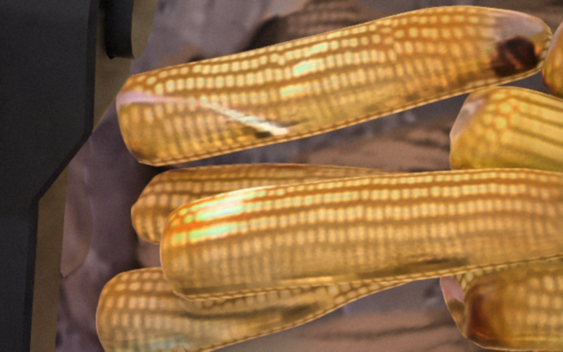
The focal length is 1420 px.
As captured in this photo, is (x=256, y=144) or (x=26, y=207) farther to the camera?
(x=256, y=144)

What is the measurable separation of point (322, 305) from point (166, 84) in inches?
5.53

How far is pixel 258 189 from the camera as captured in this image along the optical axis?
70.7 cm

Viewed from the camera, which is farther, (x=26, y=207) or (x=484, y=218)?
(x=484, y=218)

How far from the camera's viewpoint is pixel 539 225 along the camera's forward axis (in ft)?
2.175

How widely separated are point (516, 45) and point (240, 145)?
0.151m

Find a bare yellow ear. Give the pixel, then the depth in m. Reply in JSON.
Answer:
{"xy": [310, 246], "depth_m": 0.682}

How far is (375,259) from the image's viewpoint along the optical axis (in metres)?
0.678

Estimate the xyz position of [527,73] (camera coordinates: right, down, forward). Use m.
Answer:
(0.126, -0.053, 0.727)

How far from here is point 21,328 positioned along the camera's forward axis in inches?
16.29

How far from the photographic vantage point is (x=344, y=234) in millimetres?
678

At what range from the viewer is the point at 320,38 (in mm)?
736

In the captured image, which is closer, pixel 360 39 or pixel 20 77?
pixel 20 77

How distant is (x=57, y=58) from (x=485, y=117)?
1.202 feet

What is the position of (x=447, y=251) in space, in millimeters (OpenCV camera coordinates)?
(78, 36, 670)

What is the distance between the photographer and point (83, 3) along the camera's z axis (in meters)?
0.360

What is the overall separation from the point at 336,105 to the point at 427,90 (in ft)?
0.155

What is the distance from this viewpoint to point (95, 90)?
1.229 feet
